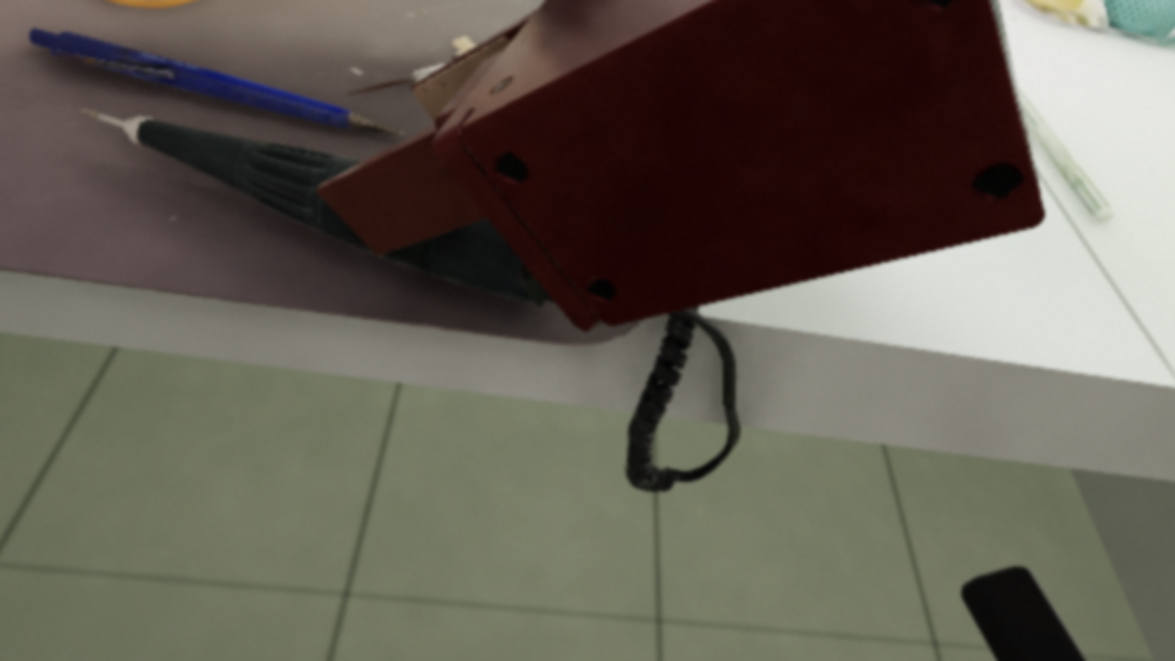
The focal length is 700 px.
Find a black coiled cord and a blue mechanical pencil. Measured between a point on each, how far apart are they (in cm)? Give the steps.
Black coiled cord: pixel (638, 440), depth ≈ 26.3 cm
Blue mechanical pencil: pixel (82, 50), depth ≈ 25.8 cm
Offset across the image ≈ 25.2 cm
Depth offset = 26.3 − 25.8 = 0.5 cm
Total distance = √(offset across the image² + depth offset²) = √(25.2² + 0.5²) = 25.2 cm
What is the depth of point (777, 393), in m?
0.291
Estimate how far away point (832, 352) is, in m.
0.268
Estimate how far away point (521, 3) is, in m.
0.357
